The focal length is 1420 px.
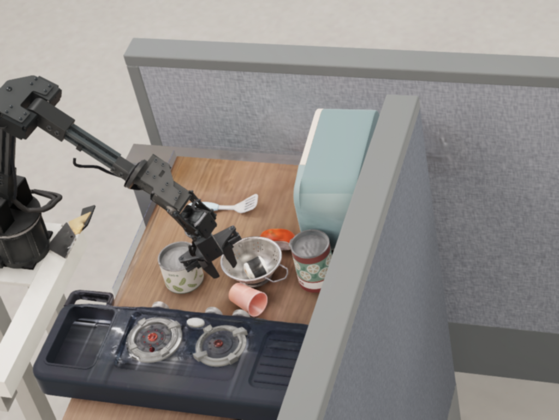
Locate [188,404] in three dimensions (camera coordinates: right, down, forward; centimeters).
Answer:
(-13.4, 28.5, 208.5)

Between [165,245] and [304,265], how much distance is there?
288 millimetres

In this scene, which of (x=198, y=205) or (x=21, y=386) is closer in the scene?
(x=198, y=205)

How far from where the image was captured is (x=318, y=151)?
7.345 feet

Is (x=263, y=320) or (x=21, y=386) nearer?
(x=263, y=320)

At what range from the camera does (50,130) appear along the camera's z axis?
6.925 ft

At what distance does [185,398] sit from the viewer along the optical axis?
6.813ft

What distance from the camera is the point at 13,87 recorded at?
6.942 ft

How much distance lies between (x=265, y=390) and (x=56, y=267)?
49.5 centimetres

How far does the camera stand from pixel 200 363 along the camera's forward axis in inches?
83.21

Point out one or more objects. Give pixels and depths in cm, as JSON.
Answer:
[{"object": "dark blue toy stove", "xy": [231, 376], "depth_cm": 208.5}, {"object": "pink cup", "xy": [243, 294], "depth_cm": 220.8}]

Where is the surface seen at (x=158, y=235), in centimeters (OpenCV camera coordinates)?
(-20.3, 4.3, 238.6)

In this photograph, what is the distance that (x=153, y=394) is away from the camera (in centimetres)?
209.1

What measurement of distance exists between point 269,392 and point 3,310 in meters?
0.804

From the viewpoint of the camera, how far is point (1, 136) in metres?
2.187

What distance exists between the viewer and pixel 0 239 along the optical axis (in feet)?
7.616

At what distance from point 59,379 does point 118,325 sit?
12.5 cm

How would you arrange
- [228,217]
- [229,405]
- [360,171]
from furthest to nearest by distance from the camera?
[228,217] → [360,171] → [229,405]
